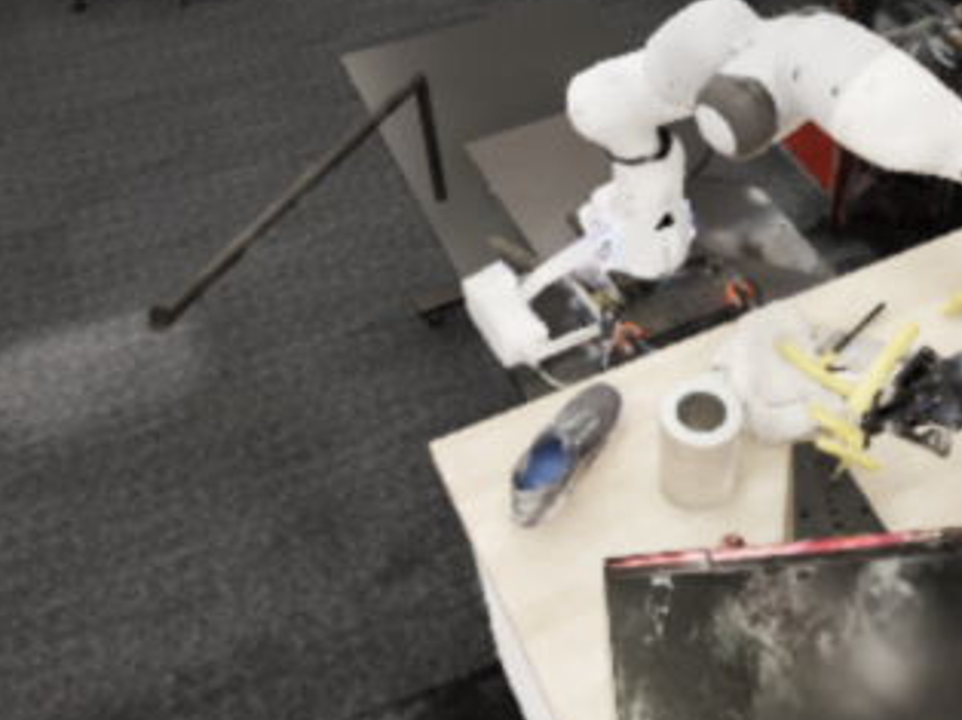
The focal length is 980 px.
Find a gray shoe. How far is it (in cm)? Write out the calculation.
Location: (580, 415)
Endpoints: (511, 520), (613, 386)
Apparent size = √((613 − 511)² + (520 − 386)²) = 168 px
True size ≈ 23.4 cm
Depth = focal length × true size ÷ apparent size = 980 × 23.4 ÷ 168 = 136.5 cm
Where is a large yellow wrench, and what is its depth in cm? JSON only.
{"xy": [908, 335], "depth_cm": 100.5}
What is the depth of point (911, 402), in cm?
106.0
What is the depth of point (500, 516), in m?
1.266
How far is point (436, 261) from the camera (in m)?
2.773
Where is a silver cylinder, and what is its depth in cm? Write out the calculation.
Location: (693, 458)
Endpoints: (659, 443), (737, 447)
Apparent size = √((737 − 659)² + (447 − 443)²) = 78 px
True size ≈ 9.6 cm
Depth = focal length × true size ÷ apparent size = 980 × 9.6 ÷ 78 = 120.6 cm
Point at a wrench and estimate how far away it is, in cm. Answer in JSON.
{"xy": [819, 369], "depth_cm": 137.0}
